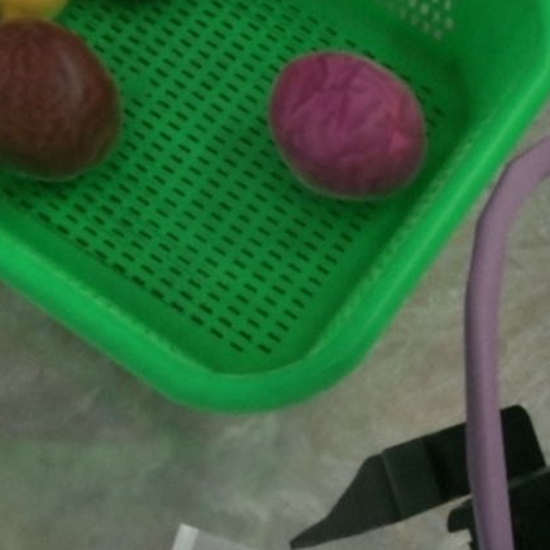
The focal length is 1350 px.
what depth is the dark brown fruit seen at (12, 114) at -> 24.5 in
What is the depth value of the purple cabbage seen at (350, 99)? -> 24.0 in
In this picture, how far from the camera is the spot at pixel (452, 514)? -> 14.7 in
Find the distance between the green plastic basket seen at (361, 291) and the camera. -> 23.4 in
What depth would a depth sensor at the camera report for the spot at pixel (330, 259)? -> 26.3 in
How far does the camera sit from the spot at pixel (515, 86)? -> 23.1 in
Measure the spot at pixel (452, 514) to the purple cabbage seen at (350, 99), straight line. -> 10.9 in
how far apart the dark brown fruit seen at (12, 114) and the green plastic basket seen at (361, 291) -> 7.1 in
